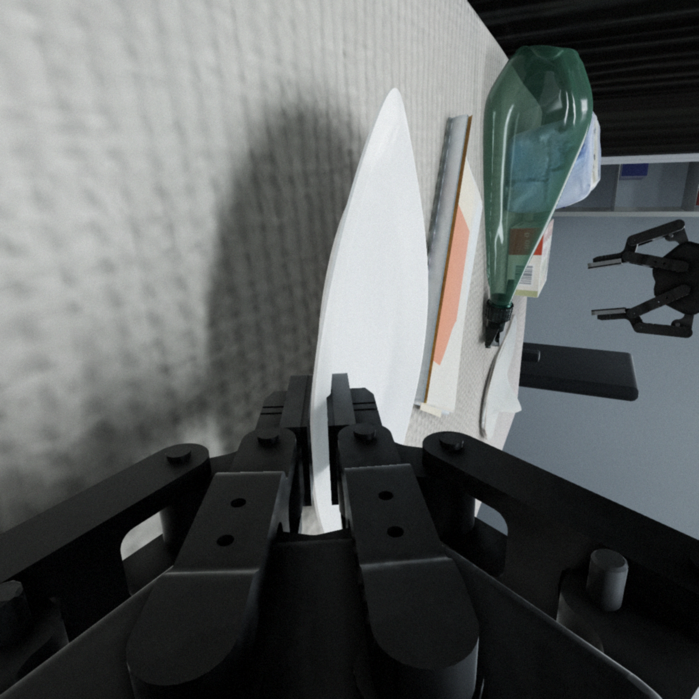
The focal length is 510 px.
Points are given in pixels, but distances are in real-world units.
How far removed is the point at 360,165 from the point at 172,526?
9.8cm

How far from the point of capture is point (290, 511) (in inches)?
4.47

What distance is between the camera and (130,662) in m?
0.05

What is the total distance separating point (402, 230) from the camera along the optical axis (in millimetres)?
251

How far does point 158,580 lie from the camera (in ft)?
0.21

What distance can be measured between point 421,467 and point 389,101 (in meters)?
0.12

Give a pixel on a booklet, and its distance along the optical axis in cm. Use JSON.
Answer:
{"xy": [449, 185], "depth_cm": 35.7}

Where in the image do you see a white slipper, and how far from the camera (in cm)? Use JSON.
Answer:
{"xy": [503, 401], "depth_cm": 72.5}

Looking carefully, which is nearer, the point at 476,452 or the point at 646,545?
the point at 646,545

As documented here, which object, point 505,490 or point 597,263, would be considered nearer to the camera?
point 505,490

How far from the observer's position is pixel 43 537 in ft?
0.27

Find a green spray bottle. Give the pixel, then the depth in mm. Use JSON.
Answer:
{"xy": [520, 197], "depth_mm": 482}

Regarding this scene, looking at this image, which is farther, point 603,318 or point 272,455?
point 603,318

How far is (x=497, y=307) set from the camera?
0.57 m

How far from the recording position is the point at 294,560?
3.07 inches

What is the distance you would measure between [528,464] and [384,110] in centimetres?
11.2

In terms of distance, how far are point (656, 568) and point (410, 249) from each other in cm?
20.8

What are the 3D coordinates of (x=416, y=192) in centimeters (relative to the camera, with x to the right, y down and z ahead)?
(3.3, -7.6, 24.7)

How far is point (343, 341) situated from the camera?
18.6 centimetres

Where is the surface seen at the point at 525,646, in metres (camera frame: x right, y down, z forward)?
(0.022, 0.037, 0.063)
